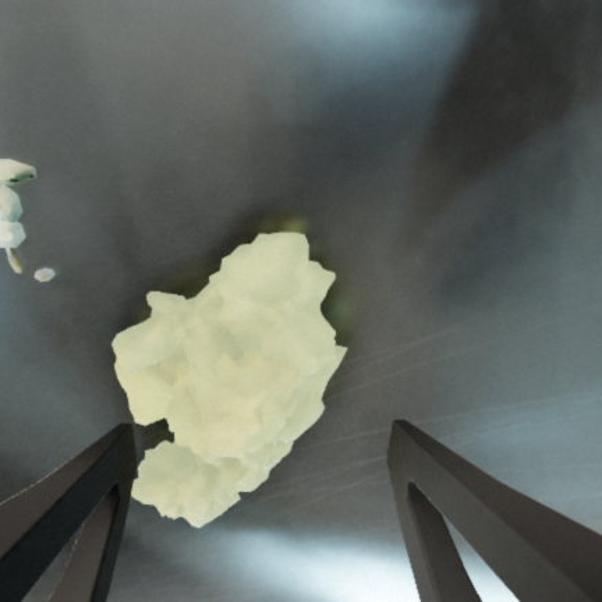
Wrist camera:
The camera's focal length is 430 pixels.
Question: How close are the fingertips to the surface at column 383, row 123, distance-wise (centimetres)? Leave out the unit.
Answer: 8.4

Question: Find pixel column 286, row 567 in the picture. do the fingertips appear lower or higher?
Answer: Higher

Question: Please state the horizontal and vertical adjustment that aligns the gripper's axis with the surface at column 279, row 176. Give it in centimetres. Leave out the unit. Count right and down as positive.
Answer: (0.4, -6.3)

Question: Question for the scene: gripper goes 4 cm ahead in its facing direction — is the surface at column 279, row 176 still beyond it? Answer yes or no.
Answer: No

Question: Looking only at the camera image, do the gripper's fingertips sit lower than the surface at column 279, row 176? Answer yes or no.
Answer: Yes

